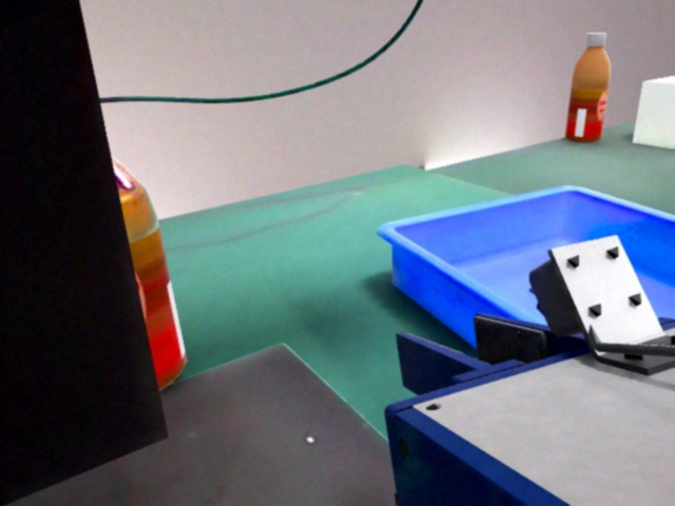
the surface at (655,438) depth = 11 cm
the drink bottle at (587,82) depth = 101 cm
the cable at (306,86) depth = 35 cm
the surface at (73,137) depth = 14 cm
